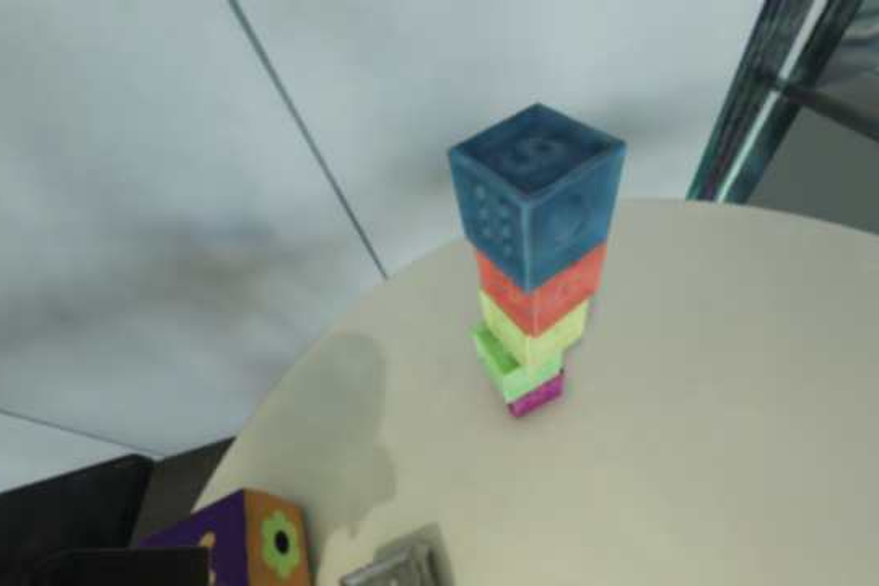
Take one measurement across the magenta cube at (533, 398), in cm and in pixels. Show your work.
Physical size ≈ 5.8 cm
Opposite edges: (512, 414), (563, 378)
Size in the image = sqrt((563 - 512)^2 + (414 - 378)^2) = 62 px
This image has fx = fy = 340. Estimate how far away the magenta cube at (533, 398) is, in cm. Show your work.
Depth = focal length * physical size / size in the image = 340 * 5.8 / 62 = 31.8 cm
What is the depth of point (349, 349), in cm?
42.1
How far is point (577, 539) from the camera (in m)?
0.278
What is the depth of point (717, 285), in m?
0.400
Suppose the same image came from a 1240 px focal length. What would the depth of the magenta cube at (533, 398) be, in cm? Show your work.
Depth = focal length * physical size / size in the image = 1240 * 5.8 / 62 = 116.0 cm
